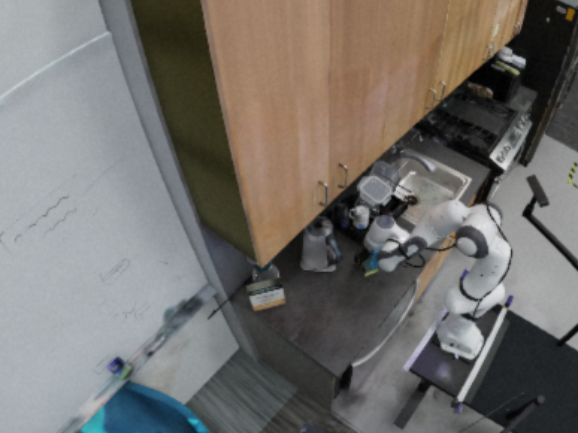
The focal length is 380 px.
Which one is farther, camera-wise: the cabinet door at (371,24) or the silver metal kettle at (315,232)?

silver metal kettle

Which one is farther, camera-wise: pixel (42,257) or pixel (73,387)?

pixel (73,387)

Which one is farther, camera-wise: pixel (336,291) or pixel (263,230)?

pixel (336,291)

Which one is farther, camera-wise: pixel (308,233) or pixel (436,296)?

pixel (436,296)

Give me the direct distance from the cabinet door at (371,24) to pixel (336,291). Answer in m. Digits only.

1.12

